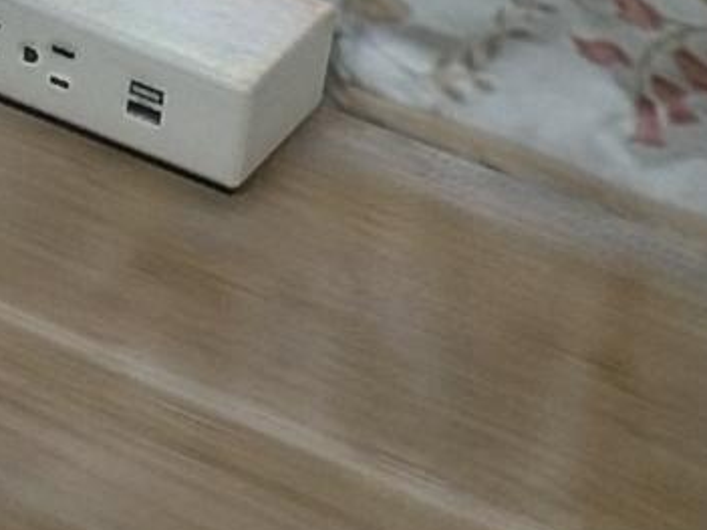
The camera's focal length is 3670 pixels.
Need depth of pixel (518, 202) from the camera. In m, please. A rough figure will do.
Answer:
The camera is 1.3 meters from pixel (518, 202).
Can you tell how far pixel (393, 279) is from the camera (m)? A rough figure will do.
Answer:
Pixel (393, 279) sits about 1.3 meters away.
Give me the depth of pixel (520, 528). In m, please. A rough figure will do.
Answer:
1.2 meters or so.
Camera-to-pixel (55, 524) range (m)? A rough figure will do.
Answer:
I'd say 1.1 meters.
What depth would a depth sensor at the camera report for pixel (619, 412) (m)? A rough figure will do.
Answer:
Somewhere near 1.2 meters.
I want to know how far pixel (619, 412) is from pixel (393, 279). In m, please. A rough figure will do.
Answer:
That's roughly 0.1 meters.
